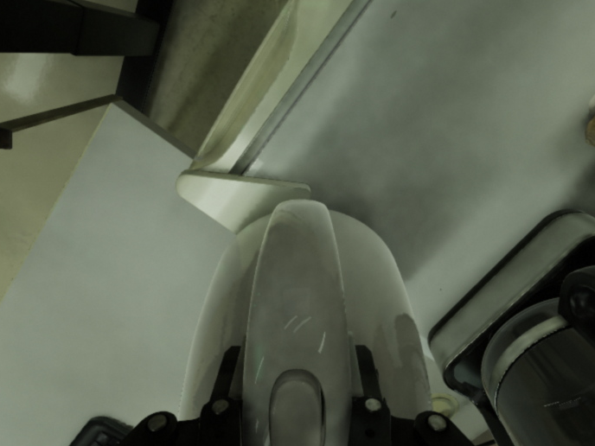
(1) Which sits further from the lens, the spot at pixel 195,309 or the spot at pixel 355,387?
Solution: the spot at pixel 195,309
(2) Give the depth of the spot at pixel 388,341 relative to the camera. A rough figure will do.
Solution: roughly 7 inches
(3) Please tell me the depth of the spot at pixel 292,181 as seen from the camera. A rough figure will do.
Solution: roughly 13 inches
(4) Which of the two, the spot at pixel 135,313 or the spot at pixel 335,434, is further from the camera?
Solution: the spot at pixel 135,313
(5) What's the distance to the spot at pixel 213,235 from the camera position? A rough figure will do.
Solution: roughly 19 inches
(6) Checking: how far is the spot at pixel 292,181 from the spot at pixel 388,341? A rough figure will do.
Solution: roughly 7 inches
